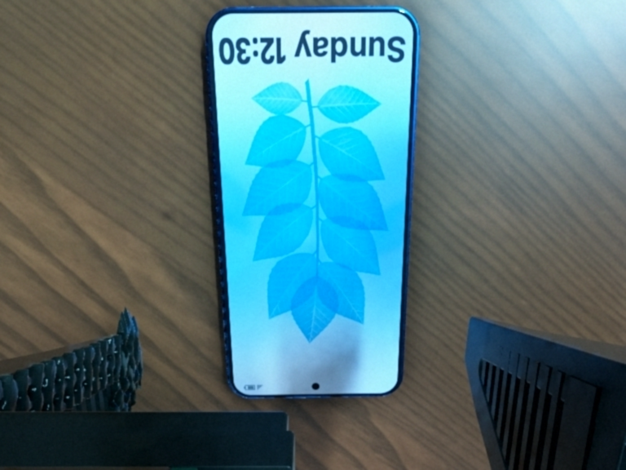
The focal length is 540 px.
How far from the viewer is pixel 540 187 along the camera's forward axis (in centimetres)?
21.4

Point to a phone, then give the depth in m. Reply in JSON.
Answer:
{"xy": [297, 267], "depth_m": 0.216}

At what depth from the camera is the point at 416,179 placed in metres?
0.214

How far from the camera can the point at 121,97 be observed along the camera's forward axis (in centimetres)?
20.6

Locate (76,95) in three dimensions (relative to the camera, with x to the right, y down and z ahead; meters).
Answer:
(-0.091, -0.053, 0.206)

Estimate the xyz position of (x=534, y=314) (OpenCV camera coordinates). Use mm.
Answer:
(95, 34, 231)

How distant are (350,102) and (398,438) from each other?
0.156 m

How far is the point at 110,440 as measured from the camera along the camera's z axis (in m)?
0.066

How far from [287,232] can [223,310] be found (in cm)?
4.3

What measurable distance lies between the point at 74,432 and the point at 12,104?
0.593ft

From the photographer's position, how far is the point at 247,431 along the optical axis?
0.068 meters

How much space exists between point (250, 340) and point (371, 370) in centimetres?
5.3

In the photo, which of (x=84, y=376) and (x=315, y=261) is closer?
(x=84, y=376)

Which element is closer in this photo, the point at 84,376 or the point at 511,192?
the point at 84,376

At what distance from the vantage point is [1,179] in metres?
0.217

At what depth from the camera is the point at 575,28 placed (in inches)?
7.69

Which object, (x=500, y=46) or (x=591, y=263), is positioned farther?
(x=591, y=263)

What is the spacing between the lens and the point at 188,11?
0.196 m
